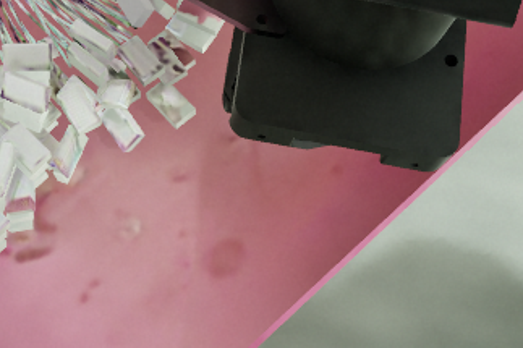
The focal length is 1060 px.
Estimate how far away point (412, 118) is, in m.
0.301
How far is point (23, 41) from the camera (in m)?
0.495
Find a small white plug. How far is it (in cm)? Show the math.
Location: (31, 60)
Endpoints: (3, 58), (51, 56)
Size in the image = sqrt((51 - 3)^2 + (58 - 56)^2) = 48 px
Physical size ≈ 2.1 cm
Depth = focal length * physical size / size in the image = 1060 * 2.1 / 48 = 46.4 cm
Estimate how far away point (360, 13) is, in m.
0.278
